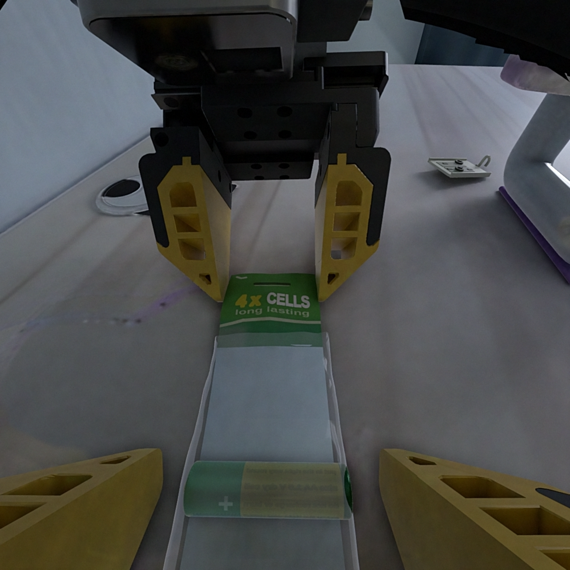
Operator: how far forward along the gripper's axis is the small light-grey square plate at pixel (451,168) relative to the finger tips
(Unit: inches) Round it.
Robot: 6 in
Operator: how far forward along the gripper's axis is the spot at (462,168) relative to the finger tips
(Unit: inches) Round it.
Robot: 6 in
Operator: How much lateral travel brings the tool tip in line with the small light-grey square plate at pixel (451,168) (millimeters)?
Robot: right by 147 mm
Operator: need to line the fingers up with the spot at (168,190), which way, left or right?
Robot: left
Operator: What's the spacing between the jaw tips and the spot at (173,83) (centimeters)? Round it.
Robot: 12 cm
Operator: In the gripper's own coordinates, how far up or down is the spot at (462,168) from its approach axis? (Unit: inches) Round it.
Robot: up by 6 in
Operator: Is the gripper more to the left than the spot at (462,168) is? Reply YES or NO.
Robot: YES
